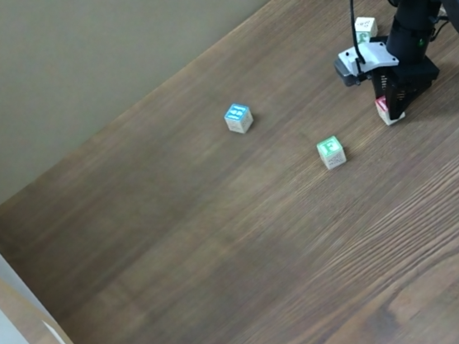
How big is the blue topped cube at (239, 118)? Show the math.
True span ~ 4.6 cm
Opposite edges: (225, 115), (252, 122)
Apparent span = sqrt((252 - 225)**2 + (122 - 115)**2) = 28 px
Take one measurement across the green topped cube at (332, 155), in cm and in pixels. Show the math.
True span ~ 4.2 cm
Opposite edges: (325, 140), (337, 165)
Apparent span = sqrt((337 - 325)**2 + (165 - 140)**2) = 28 px
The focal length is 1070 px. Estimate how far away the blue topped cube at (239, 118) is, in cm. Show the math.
Depth = focal length * true span / apparent span = 1070 * 4.6 / 28 = 175.8 cm
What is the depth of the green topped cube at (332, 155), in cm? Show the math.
Depth = focal length * true span / apparent span = 1070 * 4.2 / 28 = 160.5 cm
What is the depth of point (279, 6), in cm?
185.2
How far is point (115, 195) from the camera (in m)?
1.701
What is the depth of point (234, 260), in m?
1.553
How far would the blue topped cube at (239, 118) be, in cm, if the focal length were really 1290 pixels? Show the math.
Depth = focal length * true span / apparent span = 1290 * 4.6 / 28 = 211.9 cm
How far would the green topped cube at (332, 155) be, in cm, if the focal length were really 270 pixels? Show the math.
Depth = focal length * true span / apparent span = 270 * 4.2 / 28 = 40.5 cm
